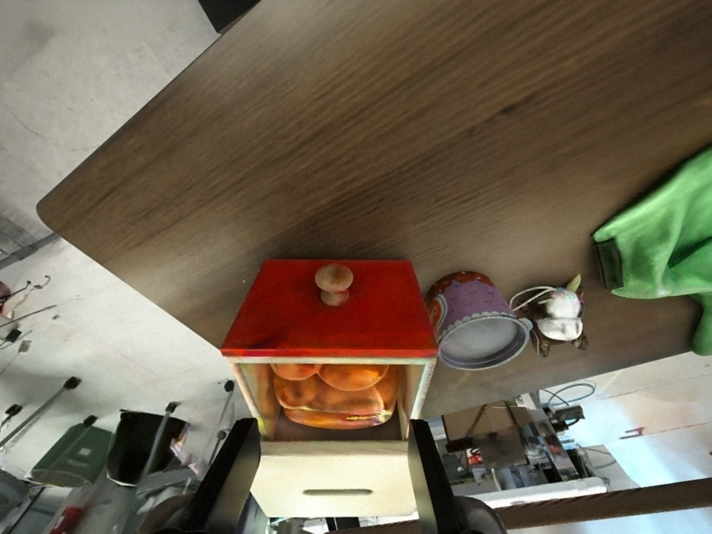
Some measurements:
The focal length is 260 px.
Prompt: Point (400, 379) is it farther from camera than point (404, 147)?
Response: Yes.

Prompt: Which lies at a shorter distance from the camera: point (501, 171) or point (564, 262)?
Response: Point (501, 171).

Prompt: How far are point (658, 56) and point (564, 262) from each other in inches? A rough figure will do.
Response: 5 inches.

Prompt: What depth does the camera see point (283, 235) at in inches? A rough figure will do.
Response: 8 inches.

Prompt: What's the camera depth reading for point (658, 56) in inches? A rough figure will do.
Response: 6 inches.

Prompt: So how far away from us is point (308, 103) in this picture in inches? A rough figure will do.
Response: 6 inches.

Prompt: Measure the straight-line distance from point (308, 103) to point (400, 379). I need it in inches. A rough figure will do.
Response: 8 inches.

